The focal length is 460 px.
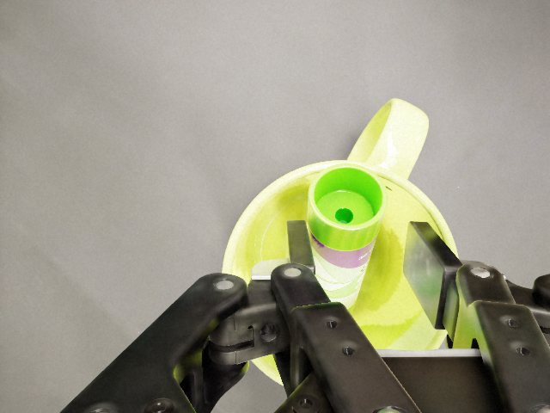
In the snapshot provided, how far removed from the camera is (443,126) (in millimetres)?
259

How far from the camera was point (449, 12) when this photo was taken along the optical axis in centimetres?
25.9

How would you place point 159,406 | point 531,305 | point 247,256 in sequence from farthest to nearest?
point 247,256
point 531,305
point 159,406

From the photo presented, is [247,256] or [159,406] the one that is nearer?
[159,406]

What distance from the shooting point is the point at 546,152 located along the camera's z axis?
260 mm

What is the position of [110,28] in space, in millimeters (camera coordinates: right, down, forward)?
(-92, -99, 256)

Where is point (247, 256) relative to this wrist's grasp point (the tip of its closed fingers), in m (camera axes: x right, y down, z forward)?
(-0.044, 0.013, 0.075)

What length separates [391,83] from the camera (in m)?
0.259

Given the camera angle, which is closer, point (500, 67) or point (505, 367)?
point (505, 367)

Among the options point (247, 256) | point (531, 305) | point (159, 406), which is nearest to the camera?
point (159, 406)

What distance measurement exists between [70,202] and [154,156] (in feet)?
0.176

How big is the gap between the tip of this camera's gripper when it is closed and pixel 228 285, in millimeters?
69

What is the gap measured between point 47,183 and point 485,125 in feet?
0.813

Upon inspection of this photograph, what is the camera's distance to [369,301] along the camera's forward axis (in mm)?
246

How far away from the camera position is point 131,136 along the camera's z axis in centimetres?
25.7

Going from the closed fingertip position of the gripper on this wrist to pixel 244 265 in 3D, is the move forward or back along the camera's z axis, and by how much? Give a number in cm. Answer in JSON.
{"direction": "forward", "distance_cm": 6.7}

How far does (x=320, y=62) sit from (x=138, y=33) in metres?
0.103

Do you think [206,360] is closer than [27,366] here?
Yes

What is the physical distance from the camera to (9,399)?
0.845 ft

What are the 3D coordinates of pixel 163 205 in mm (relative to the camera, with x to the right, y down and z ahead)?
(-62, -1, 258)

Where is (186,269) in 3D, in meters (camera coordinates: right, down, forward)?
(-0.050, 0.035, 0.258)

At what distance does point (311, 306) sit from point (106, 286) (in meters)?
0.187

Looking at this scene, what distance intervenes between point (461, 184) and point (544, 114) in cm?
6.1

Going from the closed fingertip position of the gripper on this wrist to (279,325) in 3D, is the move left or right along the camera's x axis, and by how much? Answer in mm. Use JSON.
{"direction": "left", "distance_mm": 28}

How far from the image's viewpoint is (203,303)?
11.0cm

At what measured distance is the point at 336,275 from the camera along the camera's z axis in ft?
0.587

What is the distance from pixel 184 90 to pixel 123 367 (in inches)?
7.65
